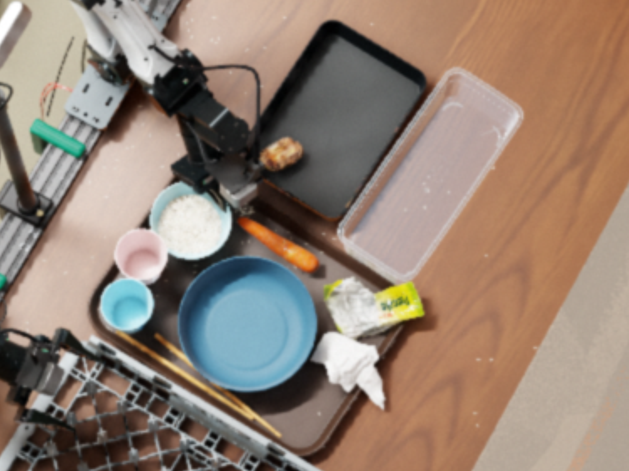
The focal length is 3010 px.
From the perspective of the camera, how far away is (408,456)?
4385 millimetres

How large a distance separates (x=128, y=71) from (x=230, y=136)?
0.203 metres

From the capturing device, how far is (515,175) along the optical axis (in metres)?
4.491

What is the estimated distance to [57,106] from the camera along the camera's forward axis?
17.317ft

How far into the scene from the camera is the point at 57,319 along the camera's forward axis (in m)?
4.417

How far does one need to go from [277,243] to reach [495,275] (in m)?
0.327

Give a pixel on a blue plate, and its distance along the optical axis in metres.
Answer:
(227, 312), 4.419 metres

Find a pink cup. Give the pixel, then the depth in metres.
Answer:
(145,252), 4.436 metres

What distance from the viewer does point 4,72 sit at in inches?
208.25

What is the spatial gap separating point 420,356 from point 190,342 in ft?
1.109

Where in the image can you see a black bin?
(363,93)

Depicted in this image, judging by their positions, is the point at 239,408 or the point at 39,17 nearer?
the point at 239,408

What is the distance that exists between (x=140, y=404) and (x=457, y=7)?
772 mm

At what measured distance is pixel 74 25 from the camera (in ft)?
17.435

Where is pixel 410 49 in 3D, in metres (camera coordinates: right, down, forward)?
(0.144, -0.280, 4.532)

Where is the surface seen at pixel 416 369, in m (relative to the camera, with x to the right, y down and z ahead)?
(0.150, 0.197, 4.416)

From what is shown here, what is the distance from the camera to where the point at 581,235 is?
4472 millimetres

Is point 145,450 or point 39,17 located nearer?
point 145,450

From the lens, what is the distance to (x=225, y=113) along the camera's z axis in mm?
4226

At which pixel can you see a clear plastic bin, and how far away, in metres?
(433, 195), 4.476 metres
